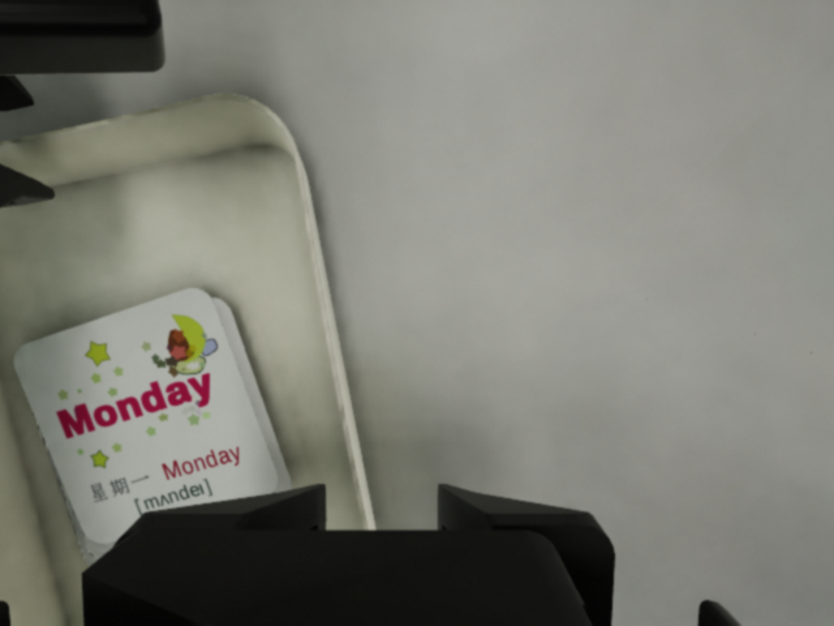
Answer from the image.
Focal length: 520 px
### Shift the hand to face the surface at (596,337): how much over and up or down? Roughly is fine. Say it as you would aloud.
right by nine centimetres, then up by four centimetres

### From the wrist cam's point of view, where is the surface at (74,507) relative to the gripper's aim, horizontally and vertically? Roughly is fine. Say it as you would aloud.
left by fifteen centimetres, then down by four centimetres

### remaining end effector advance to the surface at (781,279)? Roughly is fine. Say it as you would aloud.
seven centimetres

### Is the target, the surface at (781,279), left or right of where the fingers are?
right

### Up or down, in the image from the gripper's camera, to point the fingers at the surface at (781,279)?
up

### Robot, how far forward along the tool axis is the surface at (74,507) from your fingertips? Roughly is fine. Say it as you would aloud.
eight centimetres

